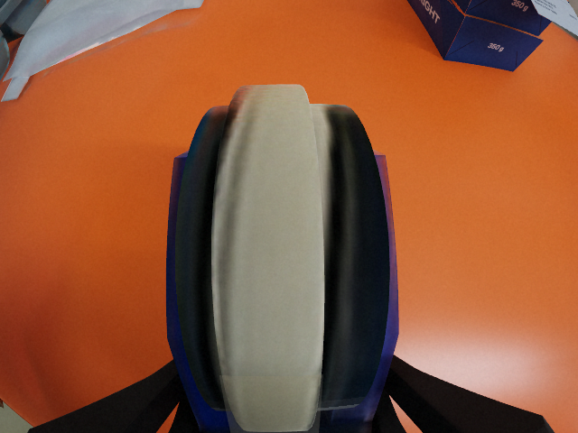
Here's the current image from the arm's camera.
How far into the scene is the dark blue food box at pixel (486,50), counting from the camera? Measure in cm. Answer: About 19.7 centimeters
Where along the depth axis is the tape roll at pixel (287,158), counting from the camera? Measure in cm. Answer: About 3.3 centimeters
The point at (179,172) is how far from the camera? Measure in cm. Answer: About 6.8 centimeters
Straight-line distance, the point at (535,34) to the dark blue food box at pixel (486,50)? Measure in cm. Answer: About 6.4 centimeters
